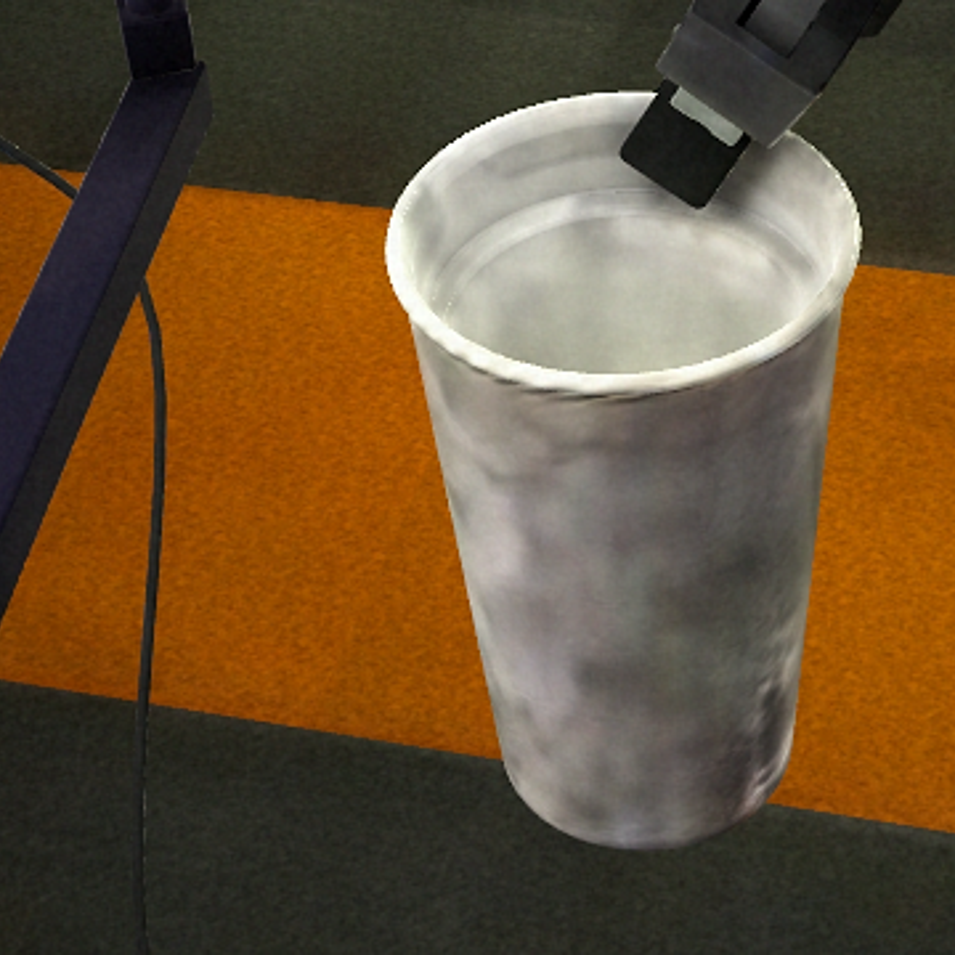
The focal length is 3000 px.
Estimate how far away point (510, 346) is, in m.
0.625
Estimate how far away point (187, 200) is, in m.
2.572
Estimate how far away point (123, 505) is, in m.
2.294
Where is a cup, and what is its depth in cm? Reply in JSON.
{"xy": [640, 401], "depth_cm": 55.0}
